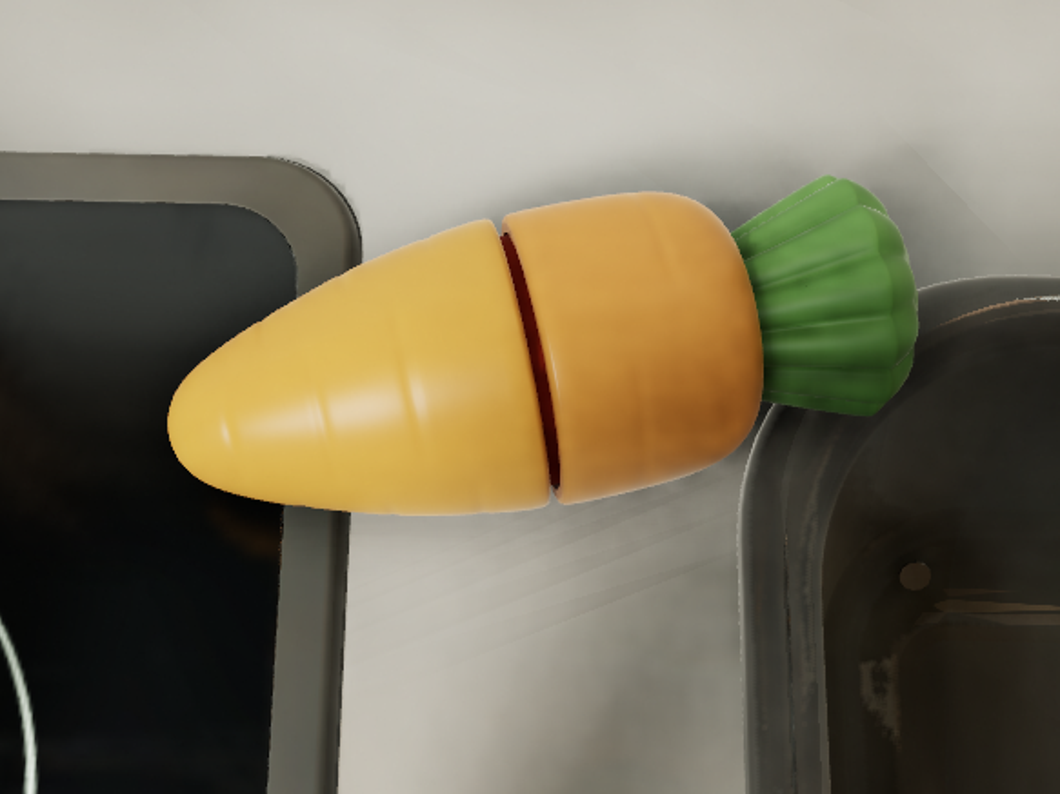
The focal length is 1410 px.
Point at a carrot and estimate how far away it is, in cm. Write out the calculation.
Position in the image: (299, 398)
Opposite edges: (332, 278), (380, 513)
Size in the image = sqrt((380 - 332)**2 + (513 - 278)**2) = 240 px
Real size ~ 2.9 cm
Depth = focal length * real size / size in the image = 1410 * 2.9 / 240 = 17.0 cm
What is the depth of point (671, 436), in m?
0.164
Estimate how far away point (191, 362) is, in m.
0.195
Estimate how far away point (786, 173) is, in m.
0.204
